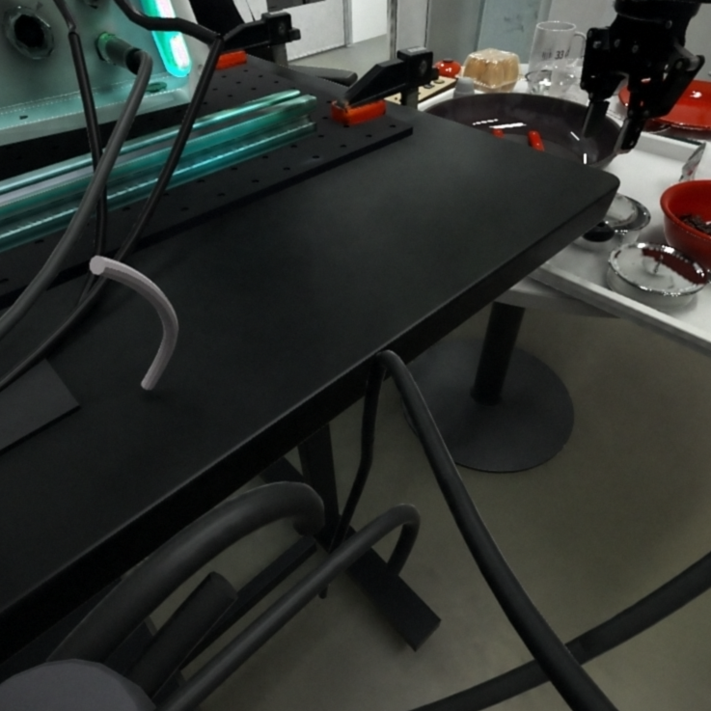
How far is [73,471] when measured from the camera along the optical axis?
17.2 centimetres

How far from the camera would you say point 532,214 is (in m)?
0.283

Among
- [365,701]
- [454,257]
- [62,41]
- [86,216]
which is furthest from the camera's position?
[365,701]

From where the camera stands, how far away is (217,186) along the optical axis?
0.307 m

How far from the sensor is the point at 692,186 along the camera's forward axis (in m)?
0.607

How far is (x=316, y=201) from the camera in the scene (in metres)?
0.303

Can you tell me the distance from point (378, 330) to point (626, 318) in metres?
0.405

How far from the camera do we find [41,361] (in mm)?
208

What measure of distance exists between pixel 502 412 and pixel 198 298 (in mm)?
1191

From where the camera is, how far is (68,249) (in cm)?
21.0

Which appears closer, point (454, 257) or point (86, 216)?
point (86, 216)

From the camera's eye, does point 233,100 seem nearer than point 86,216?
No

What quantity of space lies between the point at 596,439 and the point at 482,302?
119.2cm

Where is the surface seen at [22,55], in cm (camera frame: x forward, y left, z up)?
(27.3, 19.0, 17.1)

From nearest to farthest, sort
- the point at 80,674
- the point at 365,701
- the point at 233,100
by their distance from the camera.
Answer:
the point at 80,674
the point at 233,100
the point at 365,701

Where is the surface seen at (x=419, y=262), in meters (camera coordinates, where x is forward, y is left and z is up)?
(0.253, -0.034, 0.049)

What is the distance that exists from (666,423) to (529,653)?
73.5 centimetres

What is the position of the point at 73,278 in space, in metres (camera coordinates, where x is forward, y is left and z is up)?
(0.253, 0.149, 0.041)

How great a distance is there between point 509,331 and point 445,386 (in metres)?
0.310

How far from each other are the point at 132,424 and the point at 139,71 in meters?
0.178

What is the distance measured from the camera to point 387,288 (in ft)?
0.784

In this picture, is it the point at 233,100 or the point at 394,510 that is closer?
the point at 394,510

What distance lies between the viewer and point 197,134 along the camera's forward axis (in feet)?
0.994
